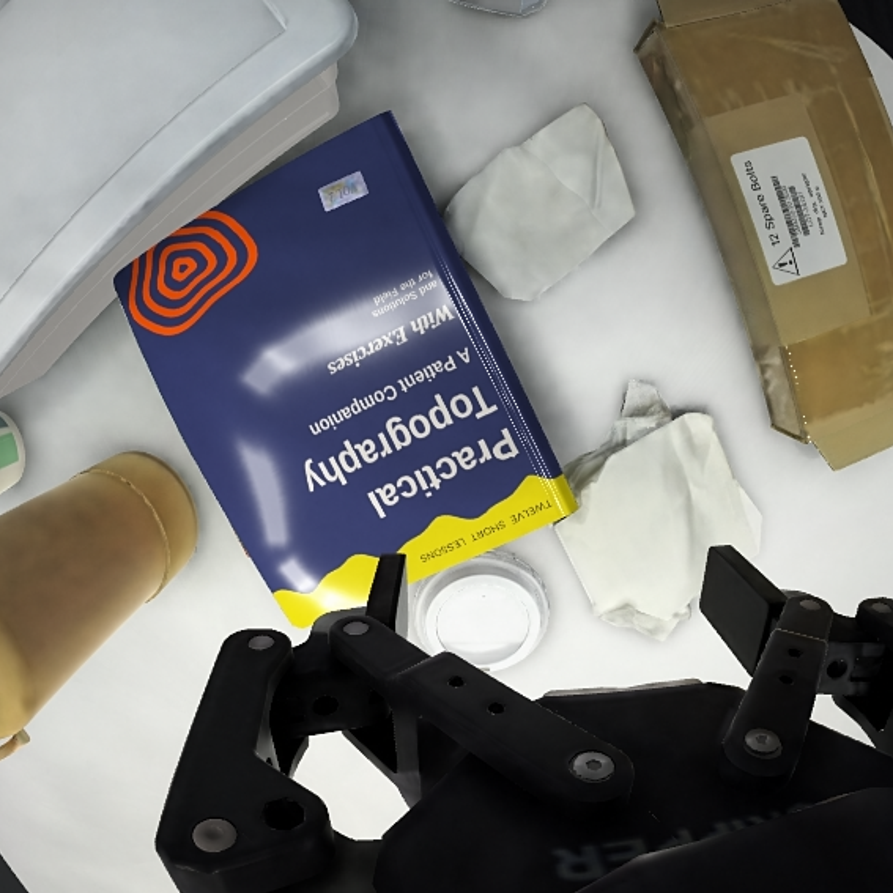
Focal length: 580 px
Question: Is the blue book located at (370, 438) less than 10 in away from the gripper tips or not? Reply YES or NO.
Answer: YES

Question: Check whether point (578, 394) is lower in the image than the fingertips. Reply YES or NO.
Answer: NO

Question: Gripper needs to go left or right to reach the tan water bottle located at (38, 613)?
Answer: left

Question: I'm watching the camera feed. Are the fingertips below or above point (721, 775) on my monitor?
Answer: above

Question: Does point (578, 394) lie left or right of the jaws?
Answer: right

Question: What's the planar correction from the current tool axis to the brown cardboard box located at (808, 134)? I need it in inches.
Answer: right 6.6 in; up 7.1 in

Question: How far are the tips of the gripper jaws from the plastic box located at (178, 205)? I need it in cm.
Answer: 25.5 cm

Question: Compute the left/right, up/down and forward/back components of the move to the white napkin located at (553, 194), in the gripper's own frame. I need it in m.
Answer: right 0.031 m; up 0.141 m; forward 0.186 m

